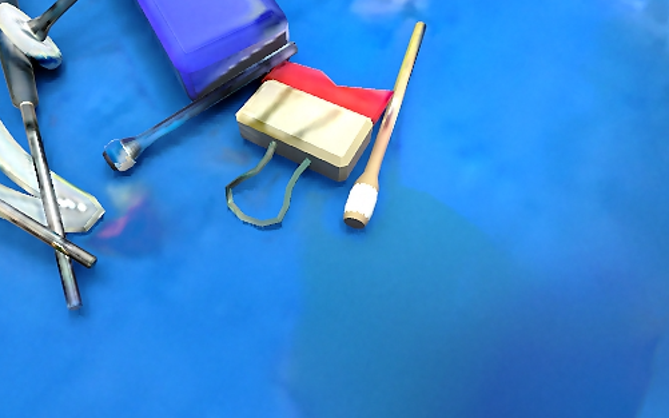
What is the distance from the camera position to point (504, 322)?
0.277ft

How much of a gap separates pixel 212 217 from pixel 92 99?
0.04 m

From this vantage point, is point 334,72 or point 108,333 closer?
point 108,333

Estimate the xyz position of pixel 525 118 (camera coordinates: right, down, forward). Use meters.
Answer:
(0.035, -0.017, 0.101)

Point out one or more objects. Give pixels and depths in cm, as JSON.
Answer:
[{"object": "cream binder clip", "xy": [303, 118], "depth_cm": 9.0}, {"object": "white-tipped stick", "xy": [358, 214], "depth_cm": 8.6}, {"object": "white wheel bur", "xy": [26, 38], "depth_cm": 9.0}]

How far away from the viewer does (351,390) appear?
0.258ft

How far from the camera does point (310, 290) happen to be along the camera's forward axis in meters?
0.09

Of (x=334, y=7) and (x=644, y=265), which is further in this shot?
(x=334, y=7)

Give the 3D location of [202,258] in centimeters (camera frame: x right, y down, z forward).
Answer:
(-2.3, 0.9, 8.6)

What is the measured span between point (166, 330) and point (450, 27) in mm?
81

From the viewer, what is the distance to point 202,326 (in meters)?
0.08

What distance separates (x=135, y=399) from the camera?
76 millimetres

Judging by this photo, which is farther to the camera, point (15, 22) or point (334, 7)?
point (334, 7)

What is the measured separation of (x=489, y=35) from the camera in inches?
4.30

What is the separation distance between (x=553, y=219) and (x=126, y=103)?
0.268ft

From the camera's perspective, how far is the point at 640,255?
91mm

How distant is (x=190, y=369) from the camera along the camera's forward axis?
0.08 metres

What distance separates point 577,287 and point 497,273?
0.042 ft
